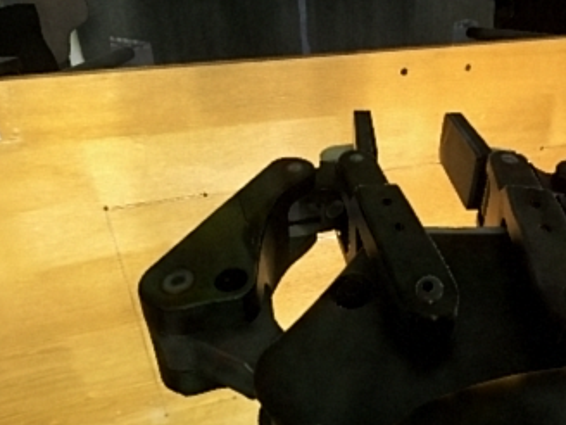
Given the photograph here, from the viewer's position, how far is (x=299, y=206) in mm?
120

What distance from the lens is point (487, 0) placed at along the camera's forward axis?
1183 mm

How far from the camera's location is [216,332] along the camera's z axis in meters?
0.086

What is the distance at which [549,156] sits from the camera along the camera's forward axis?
1.665ft

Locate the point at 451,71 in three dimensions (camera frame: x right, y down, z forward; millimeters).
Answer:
(203, -170, 442)

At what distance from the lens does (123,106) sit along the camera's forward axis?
0.434 meters

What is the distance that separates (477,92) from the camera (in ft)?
1.498

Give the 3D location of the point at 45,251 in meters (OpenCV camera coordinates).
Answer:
(-0.241, 0.029, 0.503)

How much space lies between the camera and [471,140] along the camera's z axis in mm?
132

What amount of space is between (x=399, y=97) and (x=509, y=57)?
0.147m

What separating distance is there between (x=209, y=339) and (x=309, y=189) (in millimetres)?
48

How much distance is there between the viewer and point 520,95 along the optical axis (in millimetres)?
463

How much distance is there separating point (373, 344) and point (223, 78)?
39.7cm

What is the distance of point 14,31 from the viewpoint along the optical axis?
34.62 inches

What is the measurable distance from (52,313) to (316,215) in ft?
1.642

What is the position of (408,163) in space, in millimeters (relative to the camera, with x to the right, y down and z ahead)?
(162, -67, 493)
